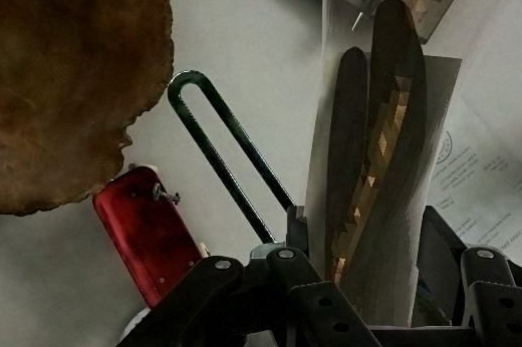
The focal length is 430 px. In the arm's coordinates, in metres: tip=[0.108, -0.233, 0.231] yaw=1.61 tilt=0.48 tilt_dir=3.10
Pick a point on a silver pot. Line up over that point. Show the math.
Silver pot: pixel (179, 109)
Spot straight below the gripper: (311, 230)
Error right in the image ≈ -0.083 m
Error up in the image ≈ 0.062 m
Image right, in the arm's axes = (cos(yaw), sin(yaw)) = (cos(1.61), sin(1.61)) = (-0.039, 0.999)
Image up, in the arm's axes = (-sin(yaw), cos(yaw)) = (-0.999, -0.039)
Move = error right · image right + error up · image up = -0.083 · (-0.039, 0.999) + 0.062 · (-0.999, -0.039) = (-0.059, -0.085) m
Target = tip + move = (0.108, -0.233) + (-0.059, -0.085) = (0.049, -0.318) m
Length of the move = √((-0.059)² + (-0.085)²) = 0.103 m
Already lined up (within 0.02 m)? 0.103 ≥ 0.02, so no
